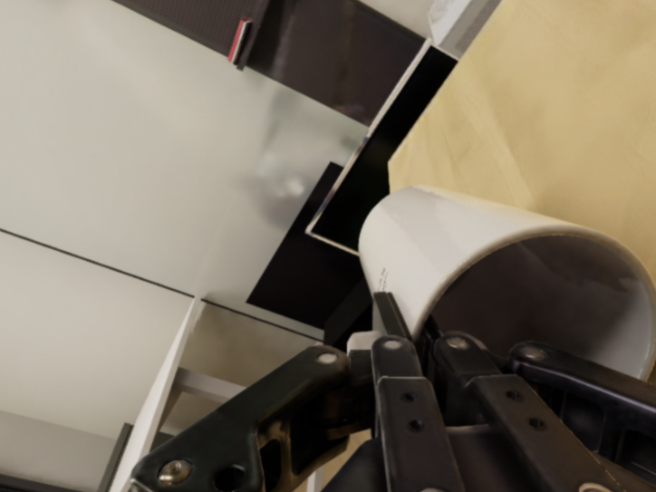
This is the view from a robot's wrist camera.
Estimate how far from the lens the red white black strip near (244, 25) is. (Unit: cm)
Roughly 127.1 centimetres.
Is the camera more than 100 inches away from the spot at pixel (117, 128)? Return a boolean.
false
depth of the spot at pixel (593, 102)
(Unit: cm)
24.3 centimetres, roughly.
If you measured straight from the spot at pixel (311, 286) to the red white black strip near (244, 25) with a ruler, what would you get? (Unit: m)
Somewhere around 1.132 metres.
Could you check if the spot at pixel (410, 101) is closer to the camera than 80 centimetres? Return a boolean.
false
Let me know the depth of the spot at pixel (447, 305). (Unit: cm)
25.3 centimetres.
